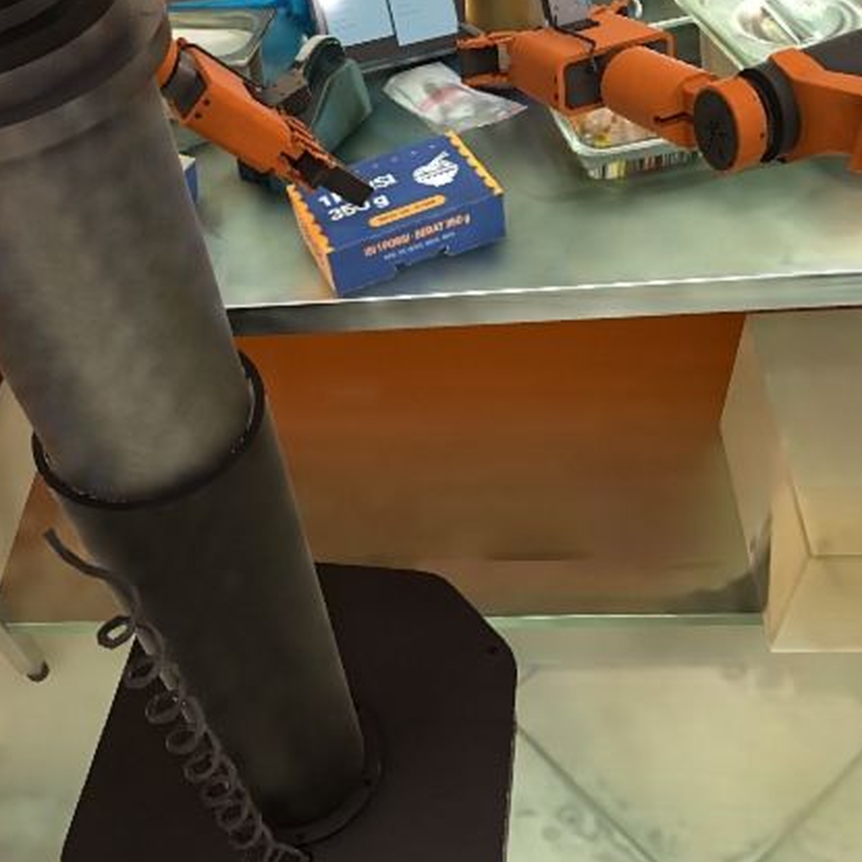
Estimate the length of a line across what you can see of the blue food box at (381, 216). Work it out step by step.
True span ~ 17.8 cm
Edges: (307, 243), (491, 178)
Span in the image = sqrt((491 - 307)**2 + (243 - 178)**2) = 195 px
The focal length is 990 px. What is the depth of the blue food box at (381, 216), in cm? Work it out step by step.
Depth = focal length * true span / span in the image = 990 * 17.8 / 195 = 90.4 cm
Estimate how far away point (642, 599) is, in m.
1.407
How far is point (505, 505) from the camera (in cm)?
153.9
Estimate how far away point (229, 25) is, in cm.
110.1
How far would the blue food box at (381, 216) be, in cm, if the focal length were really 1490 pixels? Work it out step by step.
Depth = focal length * true span / span in the image = 1490 * 17.8 / 195 = 136.0 cm
